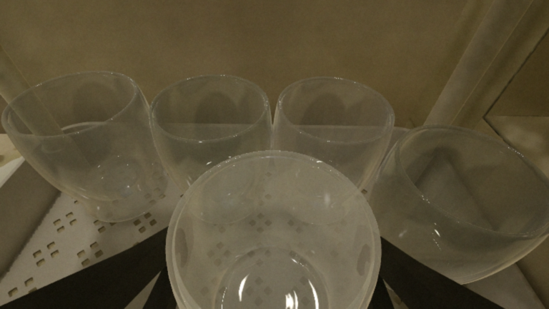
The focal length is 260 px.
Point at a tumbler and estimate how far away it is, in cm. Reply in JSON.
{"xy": [58, 140], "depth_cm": 12.6}
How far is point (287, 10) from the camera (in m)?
0.179
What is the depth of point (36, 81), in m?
0.213
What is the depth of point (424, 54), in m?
0.203
